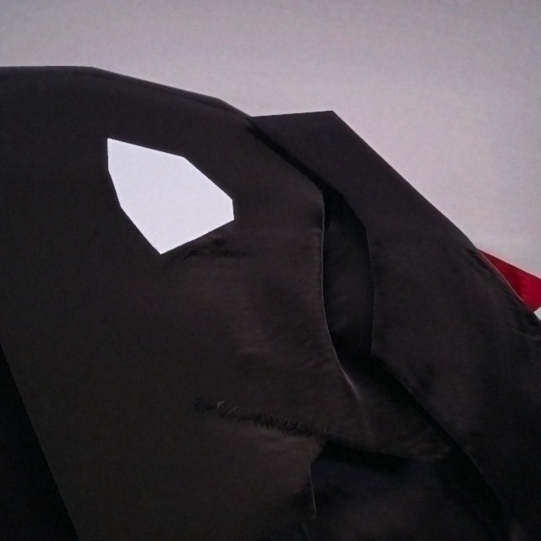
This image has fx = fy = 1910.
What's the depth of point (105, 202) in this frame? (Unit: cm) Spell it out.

Eighty-seven centimetres.

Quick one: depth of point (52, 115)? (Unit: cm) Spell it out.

Ninety-six centimetres.

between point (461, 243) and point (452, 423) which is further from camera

Point (461, 243).

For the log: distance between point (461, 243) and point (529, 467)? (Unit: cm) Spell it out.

Sixteen centimetres.

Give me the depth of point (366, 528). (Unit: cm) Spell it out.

Sixty-nine centimetres.

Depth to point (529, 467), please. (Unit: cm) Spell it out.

Seventy centimetres.

